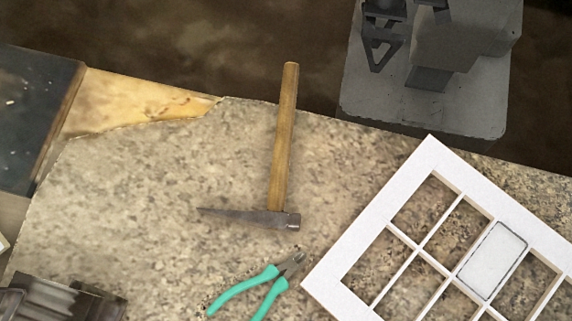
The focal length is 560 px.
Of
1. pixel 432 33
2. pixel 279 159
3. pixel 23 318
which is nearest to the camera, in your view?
pixel 23 318

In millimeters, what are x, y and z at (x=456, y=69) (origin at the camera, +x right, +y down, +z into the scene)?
(460, -247, 1499)

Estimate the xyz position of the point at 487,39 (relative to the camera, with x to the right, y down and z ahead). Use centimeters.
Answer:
(48.7, -29.2, 134.0)

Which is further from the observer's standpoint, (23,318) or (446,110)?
(446,110)

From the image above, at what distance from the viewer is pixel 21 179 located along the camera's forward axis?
839 millimetres

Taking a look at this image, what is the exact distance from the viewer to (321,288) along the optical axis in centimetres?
77.4

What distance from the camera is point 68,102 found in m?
0.883

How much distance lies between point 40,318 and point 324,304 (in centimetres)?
36.6

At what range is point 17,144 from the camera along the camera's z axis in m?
0.857

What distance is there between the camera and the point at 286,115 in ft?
2.785

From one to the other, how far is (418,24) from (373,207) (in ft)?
2.370

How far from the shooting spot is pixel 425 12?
4.254ft

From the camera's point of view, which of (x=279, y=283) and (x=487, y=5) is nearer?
(x=279, y=283)

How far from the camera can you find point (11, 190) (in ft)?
2.737

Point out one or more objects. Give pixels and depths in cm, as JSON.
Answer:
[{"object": "hammer", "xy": [278, 192], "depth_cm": 81.0}]

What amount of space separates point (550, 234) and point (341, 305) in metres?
0.314

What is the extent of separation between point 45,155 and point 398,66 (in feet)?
3.772

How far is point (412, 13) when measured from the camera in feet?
5.268
